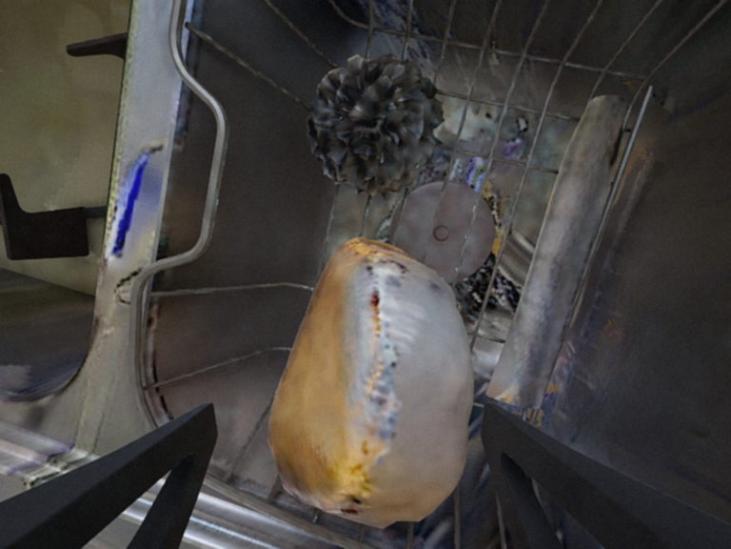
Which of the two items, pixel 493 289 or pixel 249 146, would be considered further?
pixel 493 289

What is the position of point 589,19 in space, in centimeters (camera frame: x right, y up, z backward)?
(11.5, 13.1, -16.7)

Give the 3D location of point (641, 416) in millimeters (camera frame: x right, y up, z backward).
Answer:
(171, -87, -201)

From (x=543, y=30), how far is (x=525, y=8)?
22 mm

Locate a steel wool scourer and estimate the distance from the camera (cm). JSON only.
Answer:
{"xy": [385, 136], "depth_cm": 17.9}

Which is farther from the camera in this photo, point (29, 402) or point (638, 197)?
point (638, 197)

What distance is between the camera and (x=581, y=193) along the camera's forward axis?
0.599 ft

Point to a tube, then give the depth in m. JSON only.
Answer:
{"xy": [541, 296], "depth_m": 0.198}

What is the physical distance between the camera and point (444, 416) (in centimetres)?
11.1

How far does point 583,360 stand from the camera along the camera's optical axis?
25.9cm

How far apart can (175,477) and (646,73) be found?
334 mm

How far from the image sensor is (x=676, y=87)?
210mm

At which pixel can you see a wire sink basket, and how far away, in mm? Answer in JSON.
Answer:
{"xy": [633, 134], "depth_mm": 194}

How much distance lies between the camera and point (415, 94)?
17.8cm

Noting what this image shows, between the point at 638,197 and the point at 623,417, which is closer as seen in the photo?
the point at 623,417

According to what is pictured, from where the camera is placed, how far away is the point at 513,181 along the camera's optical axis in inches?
12.30

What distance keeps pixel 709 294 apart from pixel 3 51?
0.574 m

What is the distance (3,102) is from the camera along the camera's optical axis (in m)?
0.302

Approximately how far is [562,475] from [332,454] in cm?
7.7

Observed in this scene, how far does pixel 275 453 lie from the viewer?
15.8 centimetres
